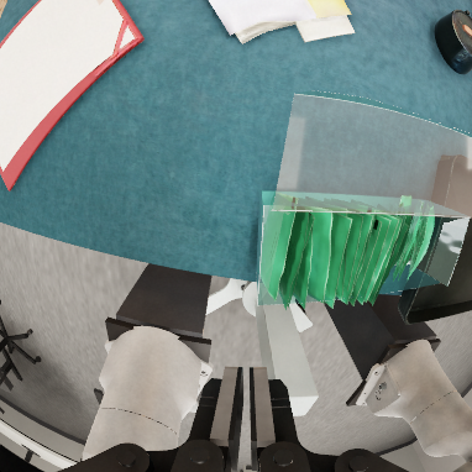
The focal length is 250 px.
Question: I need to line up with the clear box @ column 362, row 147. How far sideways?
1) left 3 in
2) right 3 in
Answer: 2

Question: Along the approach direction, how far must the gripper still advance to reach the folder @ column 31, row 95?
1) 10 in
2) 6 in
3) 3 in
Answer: 2

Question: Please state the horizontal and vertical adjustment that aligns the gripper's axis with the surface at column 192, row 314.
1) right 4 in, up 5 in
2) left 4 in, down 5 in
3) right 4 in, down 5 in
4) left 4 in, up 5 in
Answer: 2

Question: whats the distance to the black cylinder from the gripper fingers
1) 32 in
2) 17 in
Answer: 2

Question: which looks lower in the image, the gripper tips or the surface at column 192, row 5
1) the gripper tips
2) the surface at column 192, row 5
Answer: 1

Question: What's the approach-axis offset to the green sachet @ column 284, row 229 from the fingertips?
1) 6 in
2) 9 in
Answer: 1

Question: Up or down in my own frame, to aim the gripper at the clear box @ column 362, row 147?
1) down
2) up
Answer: 2

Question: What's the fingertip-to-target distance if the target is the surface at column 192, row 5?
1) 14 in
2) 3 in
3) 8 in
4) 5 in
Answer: 1

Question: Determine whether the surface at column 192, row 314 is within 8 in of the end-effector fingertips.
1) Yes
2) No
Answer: 2

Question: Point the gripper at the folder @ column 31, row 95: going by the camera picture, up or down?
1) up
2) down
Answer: 1

